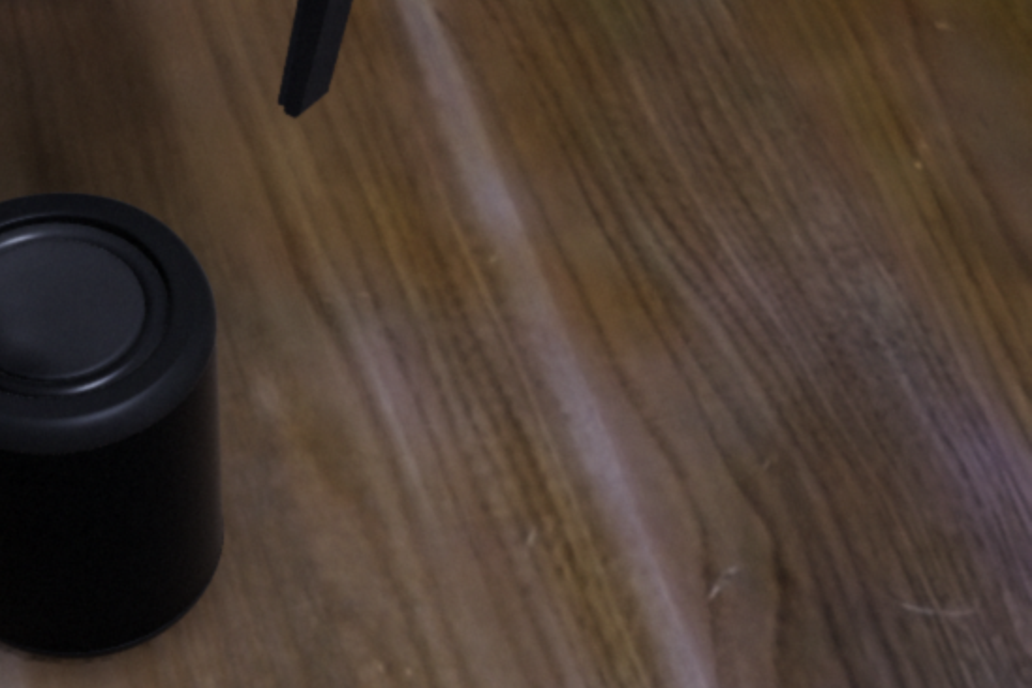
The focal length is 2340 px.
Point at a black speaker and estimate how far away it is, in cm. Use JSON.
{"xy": [85, 391], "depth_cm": 55.1}
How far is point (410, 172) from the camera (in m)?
0.73
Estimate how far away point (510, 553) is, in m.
0.65
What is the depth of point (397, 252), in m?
0.71
